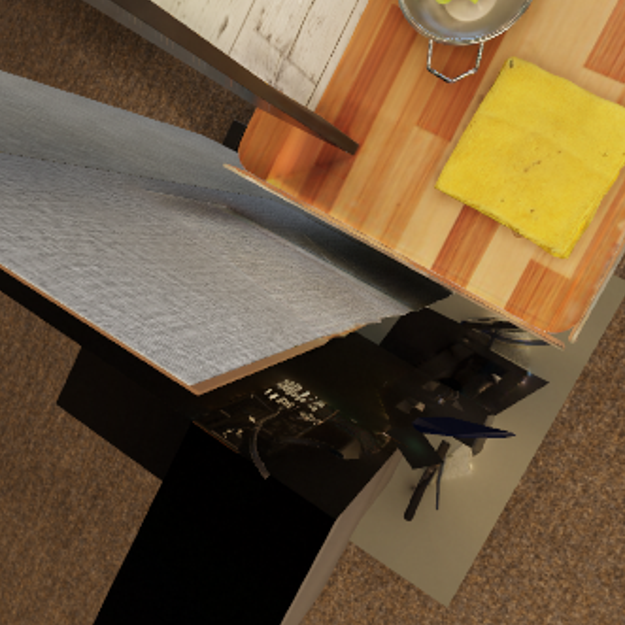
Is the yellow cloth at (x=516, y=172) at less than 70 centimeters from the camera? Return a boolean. True
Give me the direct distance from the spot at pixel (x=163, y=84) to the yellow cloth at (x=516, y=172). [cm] About 91.2 centimeters
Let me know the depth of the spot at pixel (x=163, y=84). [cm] About 110.1 centimeters
